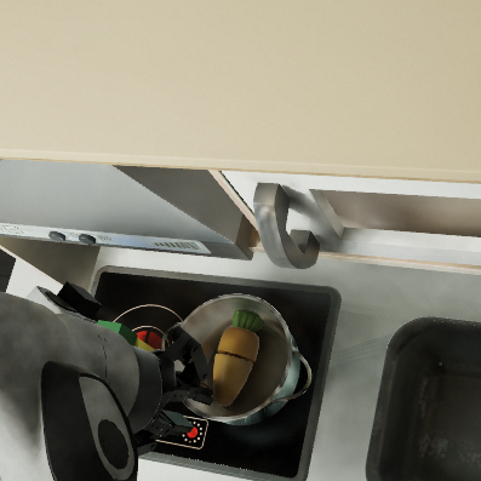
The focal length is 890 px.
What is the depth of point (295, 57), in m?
0.501
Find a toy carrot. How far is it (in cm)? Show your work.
Pixel: (235, 373)
Opposite edges: (228, 405), (234, 356)
Apparent size = sqrt((234 - 228)**2 + (405 - 356)**2) = 49 px
Real size ~ 4.7 cm
Depth = focal length * real size / apparent size = 890 * 4.7 / 49 = 85.4 cm
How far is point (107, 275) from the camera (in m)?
0.972
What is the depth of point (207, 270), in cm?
93.5
